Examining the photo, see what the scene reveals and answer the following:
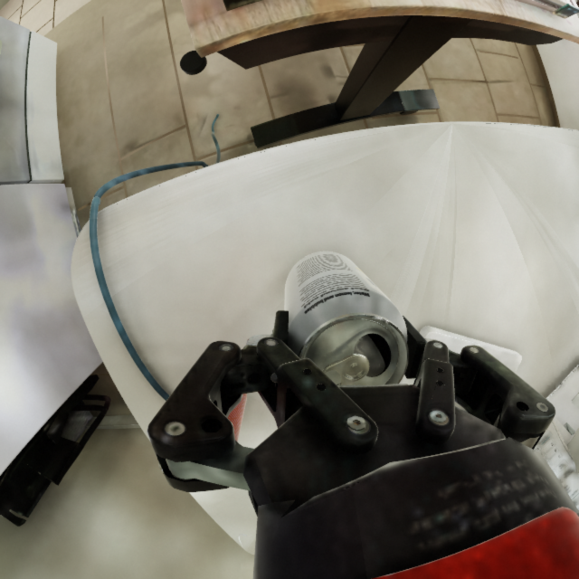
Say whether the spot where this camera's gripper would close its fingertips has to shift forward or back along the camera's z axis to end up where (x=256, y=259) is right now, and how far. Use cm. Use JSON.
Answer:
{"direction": "forward", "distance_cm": 8.7}

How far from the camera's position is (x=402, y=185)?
0.236 m

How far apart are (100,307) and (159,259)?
102 mm

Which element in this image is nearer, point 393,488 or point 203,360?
point 393,488

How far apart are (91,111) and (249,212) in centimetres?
119.5

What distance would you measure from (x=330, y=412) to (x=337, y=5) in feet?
1.081

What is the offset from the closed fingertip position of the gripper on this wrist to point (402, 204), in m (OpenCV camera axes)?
(0.074, -0.100, 0.070)

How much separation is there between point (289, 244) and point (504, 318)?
27.3 centimetres

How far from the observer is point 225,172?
0.234 meters

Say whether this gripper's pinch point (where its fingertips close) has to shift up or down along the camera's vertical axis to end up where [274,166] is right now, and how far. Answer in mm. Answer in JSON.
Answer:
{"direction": "up", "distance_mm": 128}

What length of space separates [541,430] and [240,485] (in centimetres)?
10.5

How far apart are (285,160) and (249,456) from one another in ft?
0.747

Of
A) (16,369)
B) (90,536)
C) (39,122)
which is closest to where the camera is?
(16,369)

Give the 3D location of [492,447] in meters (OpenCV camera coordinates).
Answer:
(0.035, 0.027, 0.035)

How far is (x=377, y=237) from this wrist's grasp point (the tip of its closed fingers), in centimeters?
11.7

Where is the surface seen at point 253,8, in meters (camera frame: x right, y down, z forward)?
(-0.035, -0.272, 0.178)

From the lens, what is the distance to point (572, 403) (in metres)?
0.260

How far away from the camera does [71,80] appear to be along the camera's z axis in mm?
764

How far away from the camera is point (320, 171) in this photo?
0.234 meters

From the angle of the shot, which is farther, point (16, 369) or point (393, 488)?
point (16, 369)

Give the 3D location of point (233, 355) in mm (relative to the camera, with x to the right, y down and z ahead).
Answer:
(-22, 26, 107)

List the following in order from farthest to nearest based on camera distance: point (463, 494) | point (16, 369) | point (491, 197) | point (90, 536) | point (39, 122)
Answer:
point (39, 122)
point (90, 536)
point (16, 369)
point (491, 197)
point (463, 494)

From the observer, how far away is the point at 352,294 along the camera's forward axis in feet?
0.423

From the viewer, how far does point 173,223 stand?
24.8 centimetres

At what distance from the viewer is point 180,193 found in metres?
0.239

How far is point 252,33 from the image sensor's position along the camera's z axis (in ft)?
0.641

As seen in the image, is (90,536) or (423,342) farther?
(90,536)
